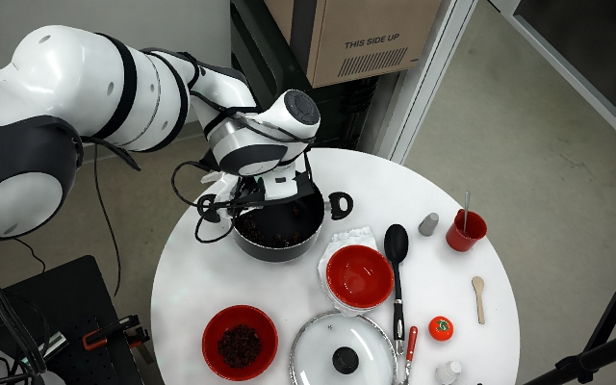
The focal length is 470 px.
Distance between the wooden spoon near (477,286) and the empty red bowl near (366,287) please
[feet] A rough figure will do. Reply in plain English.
distance from the wooden spoon near (477,286) to the empty red bowl near (366,287) is roughly 1 ft
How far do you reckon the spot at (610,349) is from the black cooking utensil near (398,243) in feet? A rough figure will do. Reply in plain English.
Between the spot at (610,349) and the black cooking utensil near (398,243), the distance is 2 ft.
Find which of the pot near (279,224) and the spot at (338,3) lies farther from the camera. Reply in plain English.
Depth comparison of the pot near (279,224) and the spot at (338,3): the farther is the pot near (279,224).
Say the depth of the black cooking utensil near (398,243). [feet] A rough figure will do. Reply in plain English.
Seen from the camera, the black cooking utensil near (398,243) lies at a depth of 4 ft.
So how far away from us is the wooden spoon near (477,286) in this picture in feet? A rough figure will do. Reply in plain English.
The distance from the camera to the wooden spoon near (477,286) is 4 ft.
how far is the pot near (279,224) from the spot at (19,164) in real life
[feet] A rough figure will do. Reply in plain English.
In the real scene, the spot at (19,164) and the pot near (279,224) are separated by 3 ft, point to point.
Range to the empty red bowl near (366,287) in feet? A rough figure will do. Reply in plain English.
The camera's distance to the empty red bowl near (366,287) comes out to 4 ft.
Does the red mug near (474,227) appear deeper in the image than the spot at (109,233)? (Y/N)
N.
